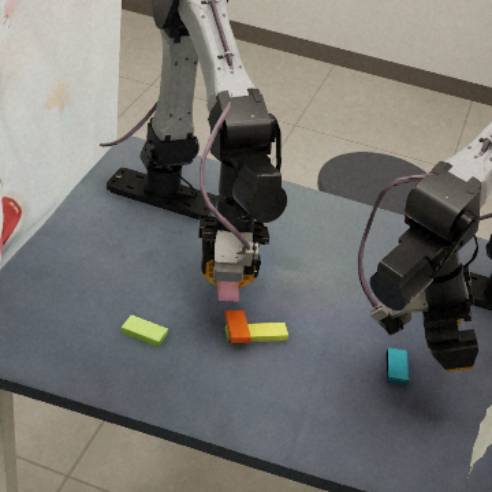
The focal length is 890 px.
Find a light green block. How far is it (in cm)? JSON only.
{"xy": [141, 330], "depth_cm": 132.8}
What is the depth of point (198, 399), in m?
1.25
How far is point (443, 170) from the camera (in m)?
1.10
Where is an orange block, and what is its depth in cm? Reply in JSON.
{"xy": [241, 325], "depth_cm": 134.2}
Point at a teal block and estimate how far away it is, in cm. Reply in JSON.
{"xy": [401, 371], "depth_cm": 132.1}
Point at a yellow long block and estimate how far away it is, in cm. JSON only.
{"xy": [275, 330], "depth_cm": 136.1}
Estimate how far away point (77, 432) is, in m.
2.11
